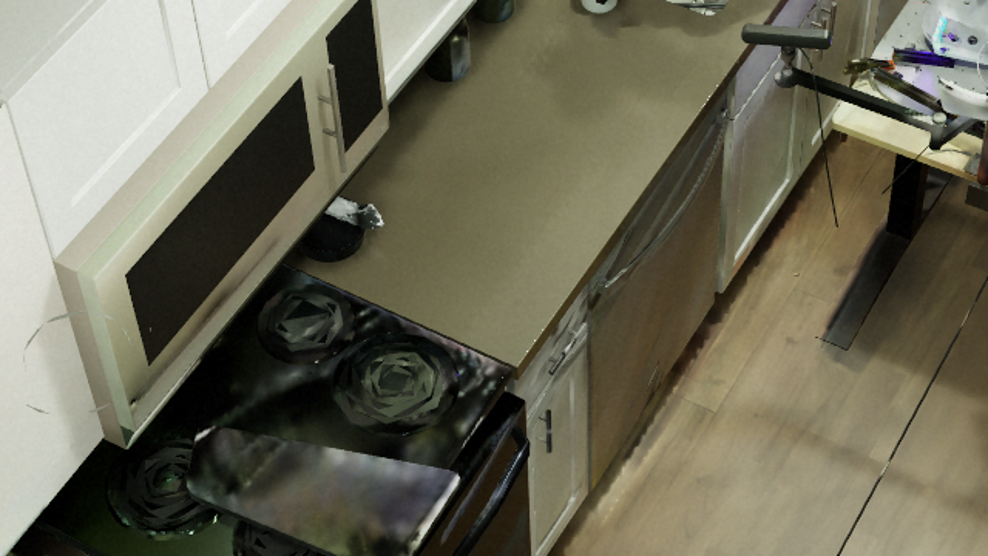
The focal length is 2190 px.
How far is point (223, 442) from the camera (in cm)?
390.4
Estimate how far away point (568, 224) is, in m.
4.254
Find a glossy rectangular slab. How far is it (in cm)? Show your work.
Pixel: (331, 488)
Endpoints: (186, 474), (436, 522)
Size in the image = sqrt((436 - 186)**2 + (522 - 474)**2) = 255 px
Physical size ~ 45.2 cm
Distance = focal length * physical size / size in the image = 2190 * 45.2 / 255 = 388.2 cm
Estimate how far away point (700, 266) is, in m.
4.913
